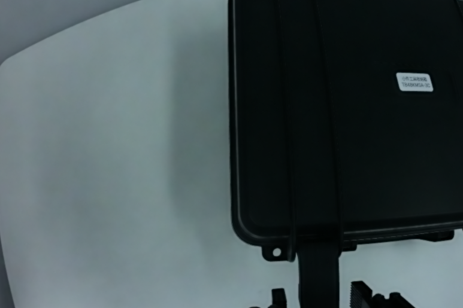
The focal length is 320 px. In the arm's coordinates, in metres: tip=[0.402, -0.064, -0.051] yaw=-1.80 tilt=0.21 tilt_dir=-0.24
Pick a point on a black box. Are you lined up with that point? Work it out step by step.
Black box: pixel (410, 126)
Going straight down, the gripper lands at: (317, 298)
Offset right in the image ≈ 0.074 m
Offset up in the image ≈ 0.110 m
Image right, in the arm's axes = (cos(yaw), sin(yaw)) = (cos(-1.80), sin(-1.80)) = (-0.227, -0.974)
Image up, in the arm's axes = (-sin(yaw), cos(yaw)) = (0.974, -0.227)
Move = offset right * image right + offset up * image up = 0.074 * (-0.227, -0.974) + 0.110 * (0.974, -0.227) = (0.090, -0.097) m
New position = tip + move = (0.402, -0.064) + (0.090, -0.097) = (0.492, -0.161) m
Distance to move = sqrt(0.090^2 + (-0.097)^2) = 0.132 m
Lined up (within 0.02 m)? 0.132 >= 0.02, so no
